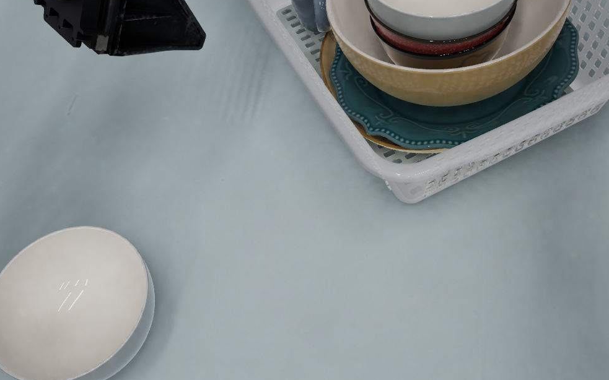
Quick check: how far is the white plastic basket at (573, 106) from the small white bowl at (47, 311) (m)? 0.414 m
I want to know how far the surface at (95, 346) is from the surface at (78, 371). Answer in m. 0.023 m
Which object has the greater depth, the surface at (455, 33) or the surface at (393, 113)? The surface at (393, 113)
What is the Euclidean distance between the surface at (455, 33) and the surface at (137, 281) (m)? 0.299 m
